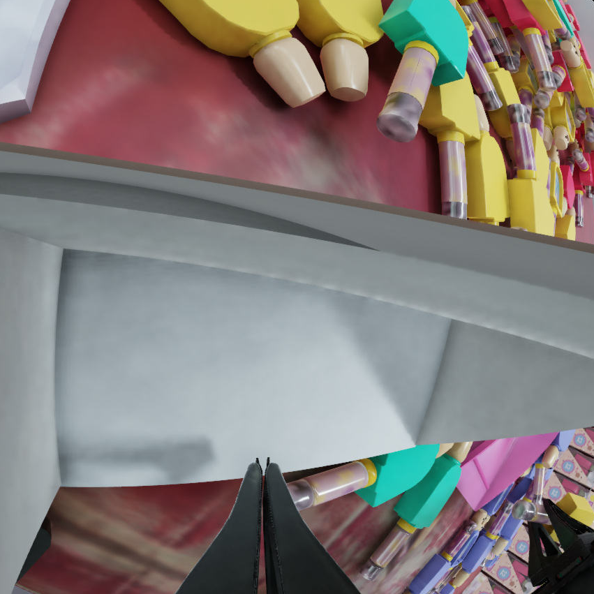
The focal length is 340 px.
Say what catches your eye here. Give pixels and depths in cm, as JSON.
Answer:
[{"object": "teal toy", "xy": [425, 49], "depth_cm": 15.5}, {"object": "yellow toy", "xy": [354, 3], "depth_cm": 15.2}]

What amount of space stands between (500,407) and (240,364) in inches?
5.89

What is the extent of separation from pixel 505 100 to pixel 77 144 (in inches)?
14.43

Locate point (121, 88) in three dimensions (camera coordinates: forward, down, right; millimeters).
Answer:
(120, -99, -74)

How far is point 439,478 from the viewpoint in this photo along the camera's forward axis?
0.270 m

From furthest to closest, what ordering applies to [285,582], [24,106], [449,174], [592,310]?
[449,174], [24,106], [285,582], [592,310]

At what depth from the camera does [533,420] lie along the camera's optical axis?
145 mm

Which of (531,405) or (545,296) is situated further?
(531,405)

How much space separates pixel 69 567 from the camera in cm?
11.8

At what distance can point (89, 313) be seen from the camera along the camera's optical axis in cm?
9.5

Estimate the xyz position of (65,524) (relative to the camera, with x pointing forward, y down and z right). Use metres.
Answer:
(0.119, 0.119, -0.123)

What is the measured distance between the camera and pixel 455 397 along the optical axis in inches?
7.49

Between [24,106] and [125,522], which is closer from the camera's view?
[24,106]

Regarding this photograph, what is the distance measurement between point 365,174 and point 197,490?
21.4 centimetres

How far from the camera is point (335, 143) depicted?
18.5 cm

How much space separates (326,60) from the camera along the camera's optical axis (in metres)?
0.162

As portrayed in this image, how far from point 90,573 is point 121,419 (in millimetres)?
138

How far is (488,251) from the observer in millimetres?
19
